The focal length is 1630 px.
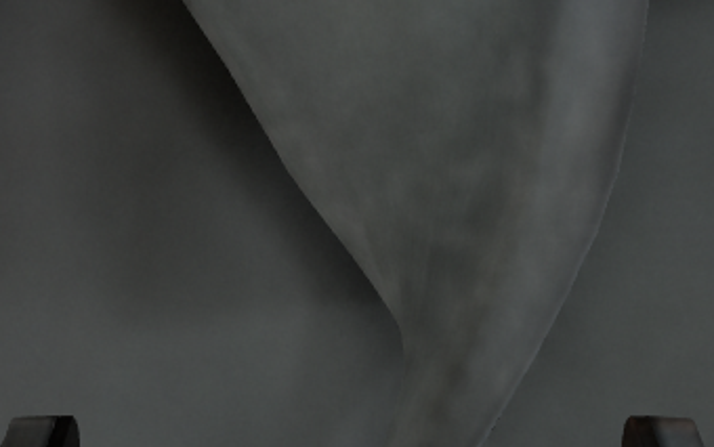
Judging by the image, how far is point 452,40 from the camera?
21.7cm

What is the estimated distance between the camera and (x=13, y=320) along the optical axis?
0.266 metres

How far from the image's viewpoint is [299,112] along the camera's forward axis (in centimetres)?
23.5

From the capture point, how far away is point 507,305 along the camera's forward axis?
21.4cm

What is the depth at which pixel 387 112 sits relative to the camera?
0.227m

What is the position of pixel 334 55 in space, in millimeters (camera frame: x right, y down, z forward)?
(-3, -23, 227)

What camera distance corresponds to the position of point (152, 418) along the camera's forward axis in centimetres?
26.7

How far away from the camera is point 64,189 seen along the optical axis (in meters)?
0.265

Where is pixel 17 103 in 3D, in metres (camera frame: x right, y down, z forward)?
(-0.055, -0.019, 0.264)

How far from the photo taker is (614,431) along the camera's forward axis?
26.8 centimetres

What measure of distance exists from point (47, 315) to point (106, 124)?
33 mm

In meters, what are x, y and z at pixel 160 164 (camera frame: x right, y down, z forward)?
(-0.032, -0.010, 0.265)

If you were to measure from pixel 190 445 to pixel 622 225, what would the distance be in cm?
7.9

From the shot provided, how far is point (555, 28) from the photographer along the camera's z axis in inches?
8.11

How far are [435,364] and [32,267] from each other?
0.078 metres
